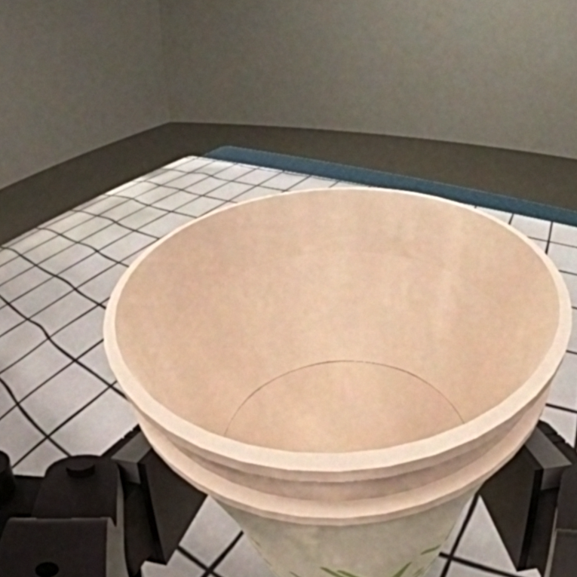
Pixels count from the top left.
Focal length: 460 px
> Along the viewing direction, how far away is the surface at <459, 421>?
Approx. 0.098 m
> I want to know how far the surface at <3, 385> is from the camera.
Approx. 0.241 m
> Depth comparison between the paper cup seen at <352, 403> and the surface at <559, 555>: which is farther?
The paper cup seen at <352, 403>
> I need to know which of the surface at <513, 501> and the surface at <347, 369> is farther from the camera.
The surface at <347, 369>
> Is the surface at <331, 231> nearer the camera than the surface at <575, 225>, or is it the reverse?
The surface at <331, 231>
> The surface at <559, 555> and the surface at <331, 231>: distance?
Approx. 0.083 m
